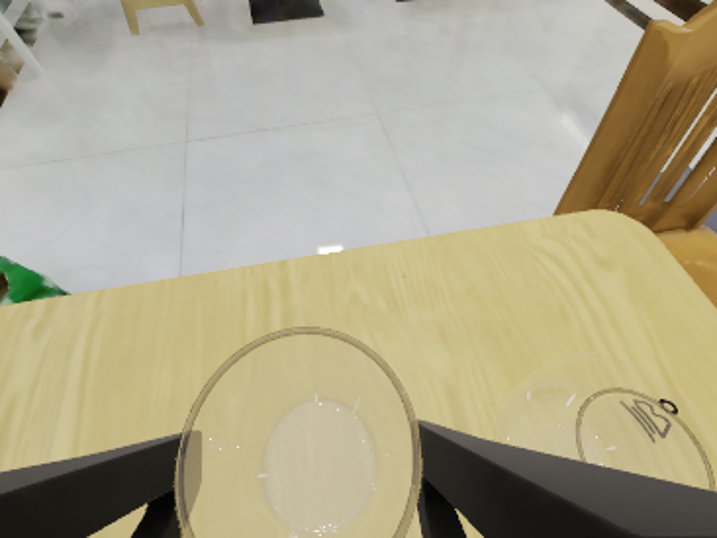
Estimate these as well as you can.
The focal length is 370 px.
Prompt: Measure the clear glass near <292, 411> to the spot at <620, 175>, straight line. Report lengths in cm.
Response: Roughly 66.3 centimetres.

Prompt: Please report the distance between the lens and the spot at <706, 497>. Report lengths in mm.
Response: Roughly 37 millimetres.

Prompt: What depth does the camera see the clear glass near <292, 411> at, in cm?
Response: Roughly 15.5 centimetres.

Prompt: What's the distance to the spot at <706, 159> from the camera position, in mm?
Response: Roughly 611 millimetres.

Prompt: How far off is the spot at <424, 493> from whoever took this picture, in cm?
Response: Roughly 8.7 centimetres.

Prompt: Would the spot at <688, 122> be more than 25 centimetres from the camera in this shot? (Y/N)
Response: Y.

